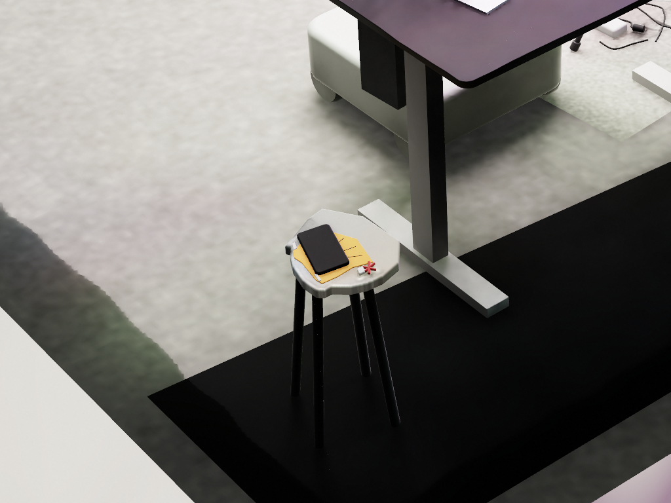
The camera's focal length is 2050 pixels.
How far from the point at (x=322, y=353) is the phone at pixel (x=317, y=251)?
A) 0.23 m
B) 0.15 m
A
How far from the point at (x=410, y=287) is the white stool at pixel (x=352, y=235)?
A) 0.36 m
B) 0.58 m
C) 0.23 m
B
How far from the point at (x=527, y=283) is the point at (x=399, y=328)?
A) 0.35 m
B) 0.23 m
A
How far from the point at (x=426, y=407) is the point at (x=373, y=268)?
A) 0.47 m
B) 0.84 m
A
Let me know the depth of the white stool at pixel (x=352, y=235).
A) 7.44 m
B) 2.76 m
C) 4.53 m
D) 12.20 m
C
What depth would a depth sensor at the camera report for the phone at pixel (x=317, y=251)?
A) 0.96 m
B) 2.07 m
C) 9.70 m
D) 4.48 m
D
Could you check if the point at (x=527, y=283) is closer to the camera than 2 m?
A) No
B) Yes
A
